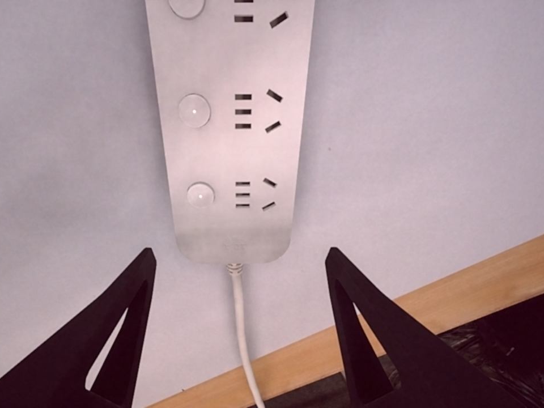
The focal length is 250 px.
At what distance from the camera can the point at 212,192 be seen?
128mm

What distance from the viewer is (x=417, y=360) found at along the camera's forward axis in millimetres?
76

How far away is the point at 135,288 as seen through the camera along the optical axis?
99 mm

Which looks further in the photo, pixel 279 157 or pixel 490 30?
pixel 490 30

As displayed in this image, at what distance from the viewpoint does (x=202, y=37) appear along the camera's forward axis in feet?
0.332

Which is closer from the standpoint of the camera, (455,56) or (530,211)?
(455,56)

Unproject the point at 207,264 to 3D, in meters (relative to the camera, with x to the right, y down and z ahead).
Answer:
(-0.051, 0.047, 0.187)

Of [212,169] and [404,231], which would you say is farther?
[404,231]

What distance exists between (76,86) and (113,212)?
7.8 centimetres

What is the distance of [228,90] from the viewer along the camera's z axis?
4.39 inches

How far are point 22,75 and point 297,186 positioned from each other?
16.9cm

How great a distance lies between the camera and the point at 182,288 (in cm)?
19.4

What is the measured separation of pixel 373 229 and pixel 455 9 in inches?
5.06

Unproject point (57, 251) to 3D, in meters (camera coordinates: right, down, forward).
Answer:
(-0.158, 0.035, 0.164)

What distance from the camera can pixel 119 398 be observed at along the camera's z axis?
0.305 feet

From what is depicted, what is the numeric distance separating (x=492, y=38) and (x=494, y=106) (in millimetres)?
37

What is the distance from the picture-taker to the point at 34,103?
0.407ft
